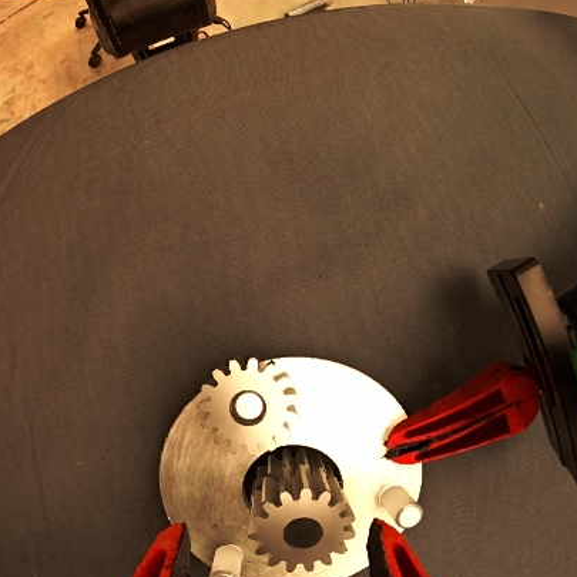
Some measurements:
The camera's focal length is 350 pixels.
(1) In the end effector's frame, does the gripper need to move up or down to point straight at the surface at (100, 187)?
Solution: Up.
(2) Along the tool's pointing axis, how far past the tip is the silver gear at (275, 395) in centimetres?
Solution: Around 5.3cm.
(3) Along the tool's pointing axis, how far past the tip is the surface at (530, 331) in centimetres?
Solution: Around 3.6cm.
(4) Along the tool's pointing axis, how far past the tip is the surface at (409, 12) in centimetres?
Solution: Around 19.7cm.
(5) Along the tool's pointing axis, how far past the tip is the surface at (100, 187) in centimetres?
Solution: Around 12.9cm.
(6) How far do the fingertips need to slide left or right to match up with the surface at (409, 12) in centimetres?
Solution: 11.0cm right.
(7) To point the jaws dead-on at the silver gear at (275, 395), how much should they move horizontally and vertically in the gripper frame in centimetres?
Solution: 0.1cm left, 2.2cm up.
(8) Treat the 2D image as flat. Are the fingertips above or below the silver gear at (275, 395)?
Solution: Below.
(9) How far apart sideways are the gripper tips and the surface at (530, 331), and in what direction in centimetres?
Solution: 10.0cm right.
